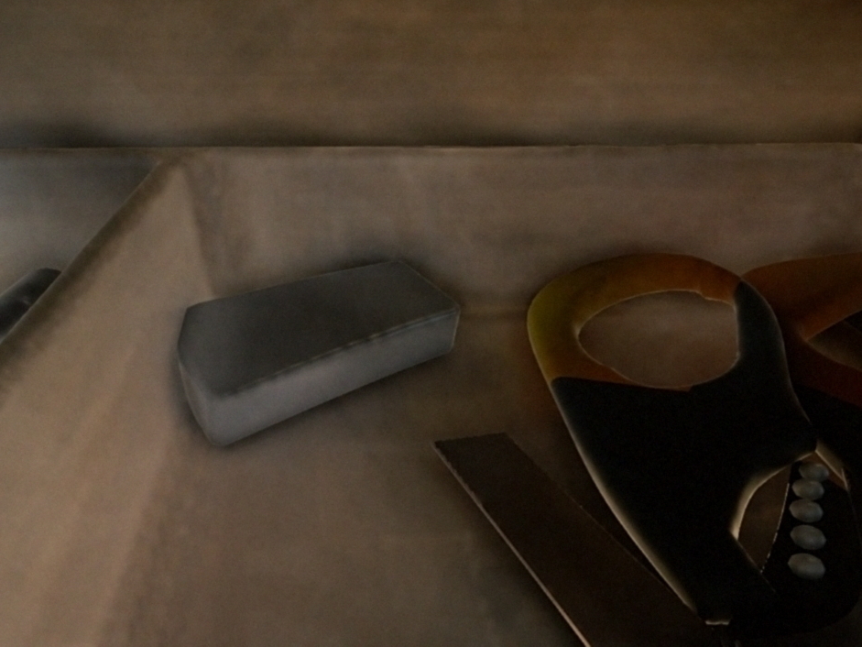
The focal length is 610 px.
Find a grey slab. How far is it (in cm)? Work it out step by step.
Pixel: (332, 333)
Endpoints: (184, 385), (430, 282)
Size in the image = √((430 − 184)² + (385 − 282)²) = 267 px
True size ≈ 6.3 cm
Depth = focal length × true size / size in the image = 610 × 6.3 / 267 = 14.4 cm
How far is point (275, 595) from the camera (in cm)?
9.4
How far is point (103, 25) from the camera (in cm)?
14.9
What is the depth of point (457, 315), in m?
0.15
